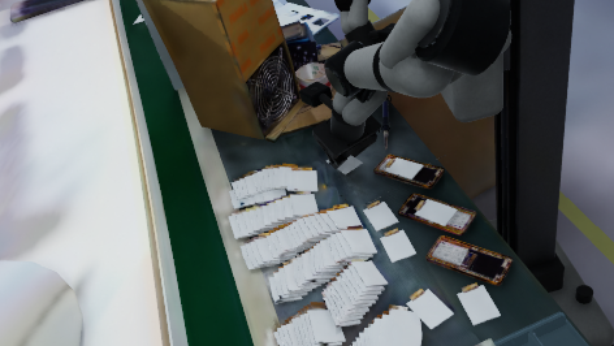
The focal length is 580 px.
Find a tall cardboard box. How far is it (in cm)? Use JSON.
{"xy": [186, 9], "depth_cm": 103.2}
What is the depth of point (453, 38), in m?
0.546
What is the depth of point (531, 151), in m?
1.181
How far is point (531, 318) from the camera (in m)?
0.798
